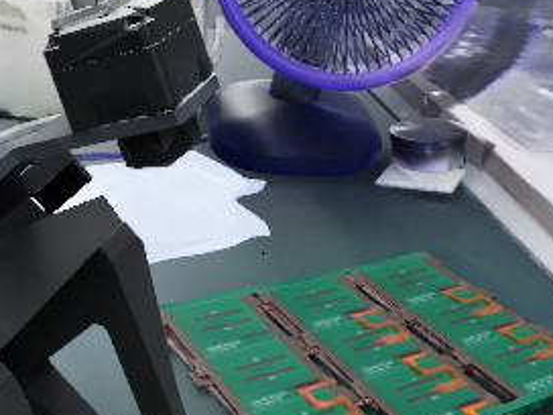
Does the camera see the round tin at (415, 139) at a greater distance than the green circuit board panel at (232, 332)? yes
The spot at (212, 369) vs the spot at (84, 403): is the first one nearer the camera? no
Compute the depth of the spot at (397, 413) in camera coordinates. The picture puts the spot at (397, 413) at a depth of 387 mm.
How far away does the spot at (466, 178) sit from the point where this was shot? From the viewpoint of this photo, the spot at (466, 178) is 593 mm away.
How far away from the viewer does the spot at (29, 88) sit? Measured from the camera, the spot at (29, 88) is 623 mm away.
